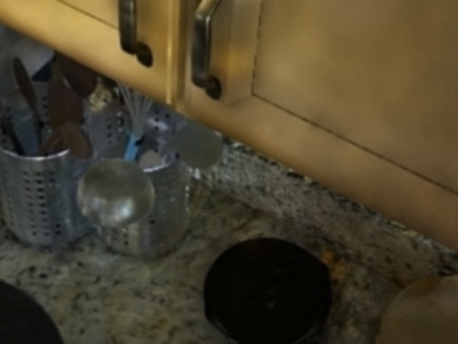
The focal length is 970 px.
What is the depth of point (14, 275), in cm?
120.3
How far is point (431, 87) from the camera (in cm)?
59.0
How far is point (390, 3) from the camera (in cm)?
56.5
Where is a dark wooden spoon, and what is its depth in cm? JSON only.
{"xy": [23, 84], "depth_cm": 115.5}
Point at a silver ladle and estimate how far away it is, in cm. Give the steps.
Location: (110, 184)
Edges: (77, 194), (154, 194)
Apparent size = 154 - 77 = 77 px
True size ≈ 8.1 cm
Distance from the camera = focal length × true size / apparent size = 970 × 8.1 / 77 = 102.0 cm
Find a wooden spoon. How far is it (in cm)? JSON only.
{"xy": [76, 144], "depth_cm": 107.7}
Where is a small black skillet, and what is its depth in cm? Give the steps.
Location: (256, 292)
Edges: (203, 290), (331, 290)
Apparent size = 331 - 203 = 128 px
True size ≈ 15.7 cm
Distance from the camera = focal length × true size / apparent size = 970 × 15.7 / 128 = 119.0 cm
